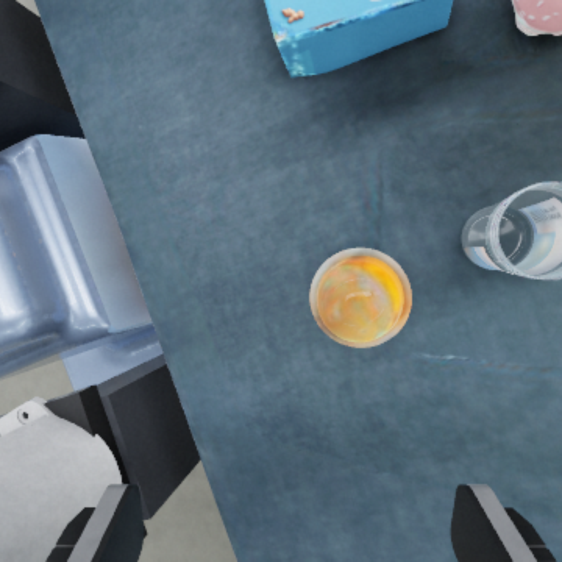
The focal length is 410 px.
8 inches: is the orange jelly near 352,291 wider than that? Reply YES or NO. NO
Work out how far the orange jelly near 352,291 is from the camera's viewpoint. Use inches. 12.5 inches
